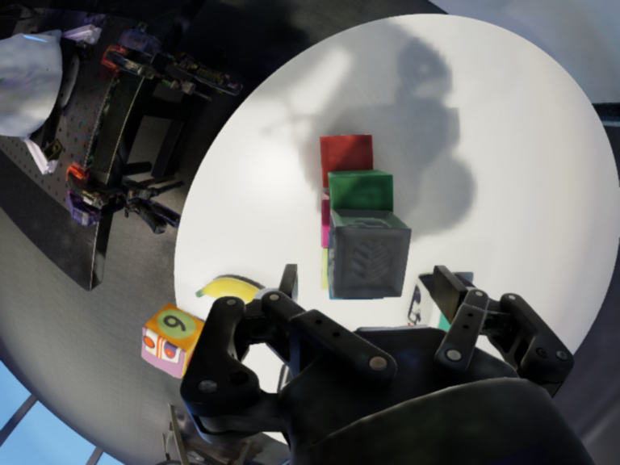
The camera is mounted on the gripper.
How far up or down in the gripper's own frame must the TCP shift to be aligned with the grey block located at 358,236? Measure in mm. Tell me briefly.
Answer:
It's 19 mm up in the gripper's frame.
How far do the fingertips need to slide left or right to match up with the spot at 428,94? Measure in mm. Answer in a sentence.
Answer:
Seen from the wrist camera, the spot at 428,94 is offset from the fingertips by 111 mm right.
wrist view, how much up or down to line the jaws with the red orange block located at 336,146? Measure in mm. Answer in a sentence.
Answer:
According to the wrist camera, the red orange block located at 336,146 sits relative to the claw's center line at 80 mm up.
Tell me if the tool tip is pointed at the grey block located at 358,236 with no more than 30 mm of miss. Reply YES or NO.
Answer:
YES.
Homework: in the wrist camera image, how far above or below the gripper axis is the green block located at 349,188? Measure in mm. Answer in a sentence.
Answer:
In the tool frame, the green block located at 349,188's up/down displacement from the approach line is 44 mm up.
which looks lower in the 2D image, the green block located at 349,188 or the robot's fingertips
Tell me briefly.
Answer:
The robot's fingertips are lower in the 2D image.
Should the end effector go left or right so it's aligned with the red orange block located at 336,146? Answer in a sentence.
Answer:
Relative to the gripper, the red orange block located at 336,146 is on the left.
